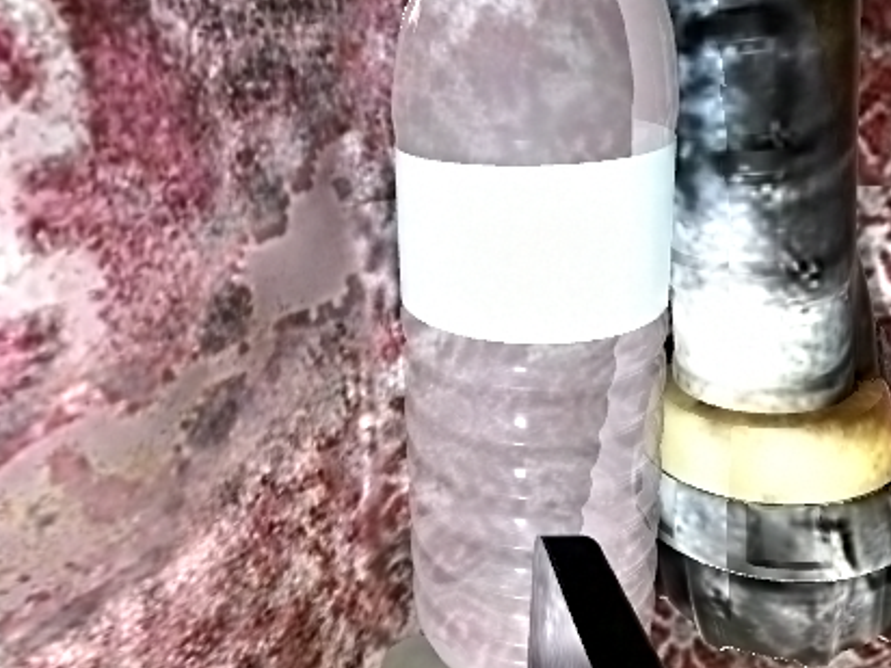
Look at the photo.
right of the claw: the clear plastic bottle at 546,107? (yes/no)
yes
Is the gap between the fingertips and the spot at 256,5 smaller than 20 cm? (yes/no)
yes
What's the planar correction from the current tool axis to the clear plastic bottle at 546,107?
right 0.048 m, up 0.052 m
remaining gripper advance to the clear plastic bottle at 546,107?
roughly 0.072 m
